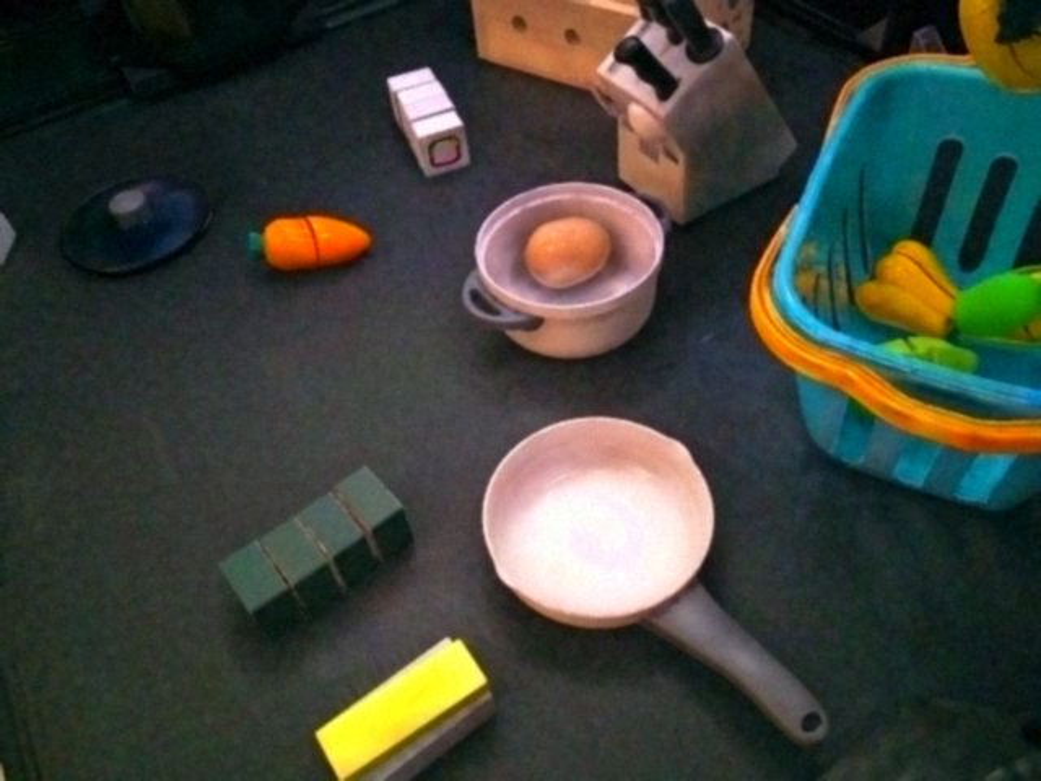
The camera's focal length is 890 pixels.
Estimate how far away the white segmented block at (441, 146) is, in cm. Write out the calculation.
Actual size ≈ 4.1 cm
Edge pixels: (433, 117), (448, 170)
Size in pixels = √((448 - 433)² + (170 - 117)²) = 55 px
Distance = focal length × actual size / size in pixels = 890 × 4.1 / 55 = 66.3 cm
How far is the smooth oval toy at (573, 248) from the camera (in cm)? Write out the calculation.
Actual size ≈ 5.6 cm
Edge pixels: (527, 264), (608, 237)
Size in pixels = √((608 - 527)² + (264 - 237)²) = 85 px
Distance = focal length × actual size / size in pixels = 890 × 5.6 / 85 = 58.6 cm
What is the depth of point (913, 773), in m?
0.360
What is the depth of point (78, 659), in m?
0.461
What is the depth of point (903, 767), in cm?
36.2
